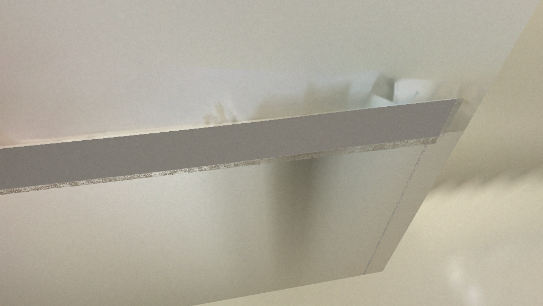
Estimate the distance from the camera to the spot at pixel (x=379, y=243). In this image, the depth of the spot at pixel (x=379, y=243) is roughly 1000 mm.
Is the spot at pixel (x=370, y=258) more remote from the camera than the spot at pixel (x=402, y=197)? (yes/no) Yes.
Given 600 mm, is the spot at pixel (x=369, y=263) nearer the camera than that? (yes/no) No.
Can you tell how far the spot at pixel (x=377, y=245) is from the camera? The spot at pixel (x=377, y=245) lies at roughly 1012 mm from the camera.
